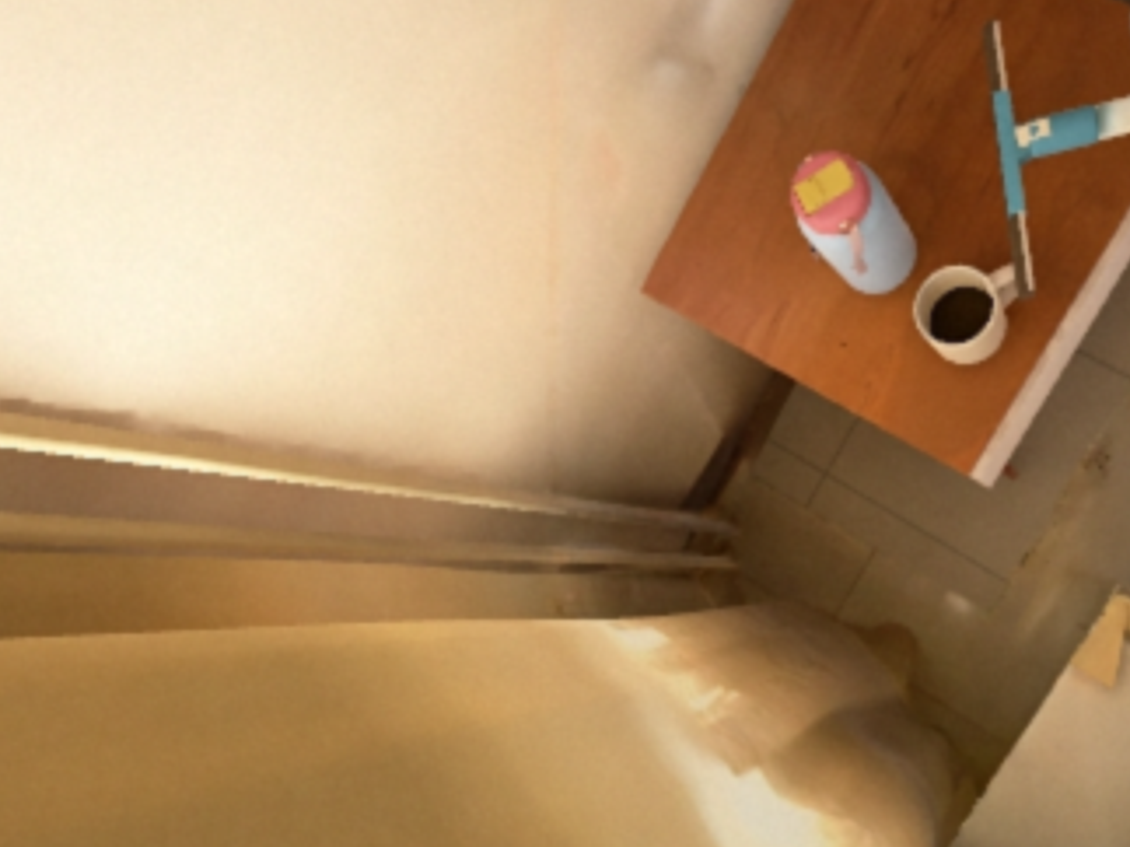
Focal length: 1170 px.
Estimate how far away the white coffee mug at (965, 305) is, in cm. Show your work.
True size ≈ 9.7 cm
Endpoints: (963, 266), (968, 363)
Apparent size = sqrt((968 - 963)^2 + (363 - 266)^2) = 97 px
Distance from the camera = focal length * true size / apparent size = 1170 * 9.7 / 97 = 117.0 cm
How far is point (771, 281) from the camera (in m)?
1.32
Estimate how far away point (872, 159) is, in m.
1.29
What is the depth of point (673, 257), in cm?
136.4
